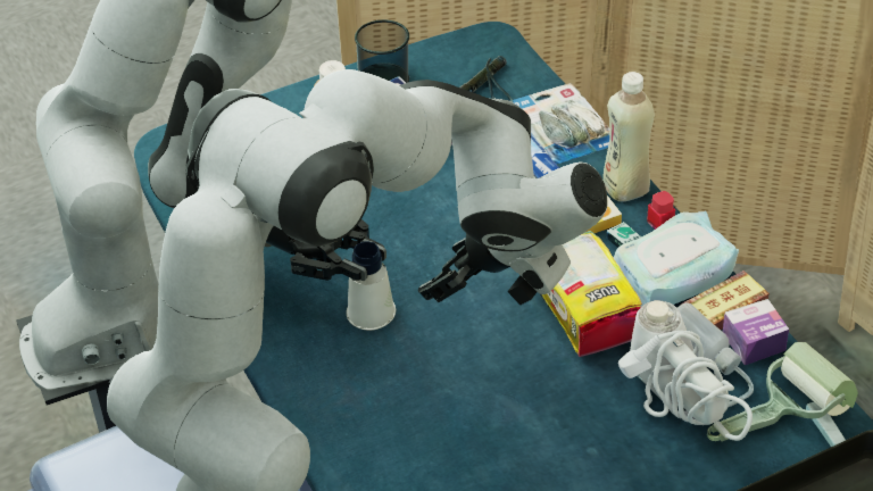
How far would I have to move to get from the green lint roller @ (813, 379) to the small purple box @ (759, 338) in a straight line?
approx. 0.11 metres
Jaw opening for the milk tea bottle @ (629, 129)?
approx. 0.06 metres
